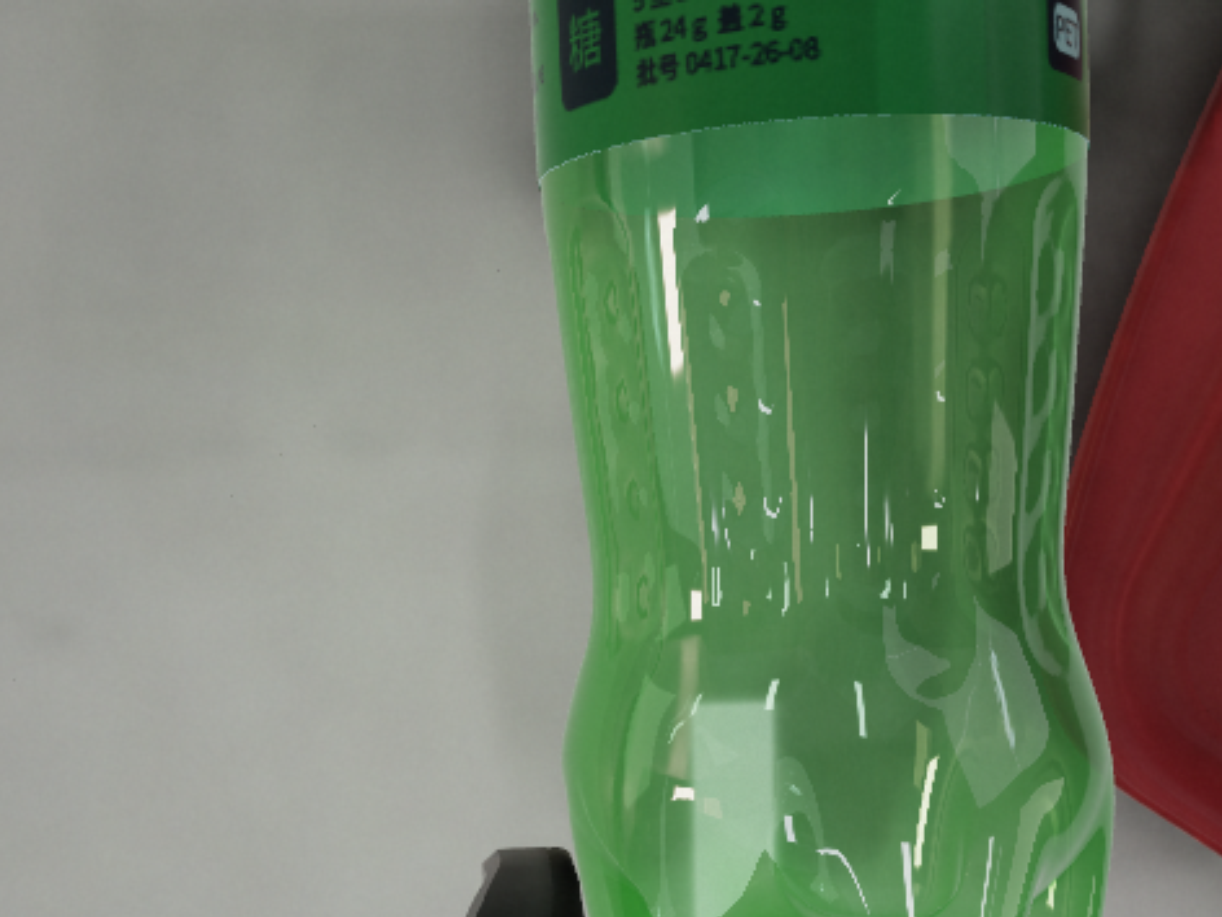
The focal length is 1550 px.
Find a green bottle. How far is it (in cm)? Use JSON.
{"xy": [777, 739], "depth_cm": 15.6}
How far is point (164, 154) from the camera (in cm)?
20.4
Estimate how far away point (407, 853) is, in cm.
21.5
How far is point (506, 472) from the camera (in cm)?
21.2
